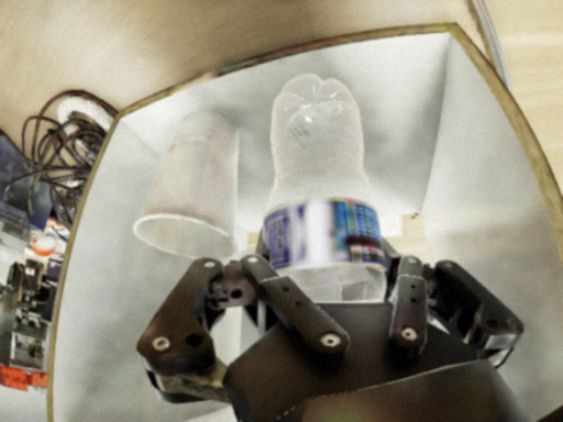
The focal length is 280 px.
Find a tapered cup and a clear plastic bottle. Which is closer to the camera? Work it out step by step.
Tapered cup: at (188, 185), depth ≈ 18.2 cm
Clear plastic bottle: at (323, 186), depth ≈ 13.3 cm
Depths: 13.3 < 18.2
Answer: clear plastic bottle
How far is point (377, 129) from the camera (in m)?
0.240
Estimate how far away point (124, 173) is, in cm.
23.2
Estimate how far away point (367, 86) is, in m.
0.197
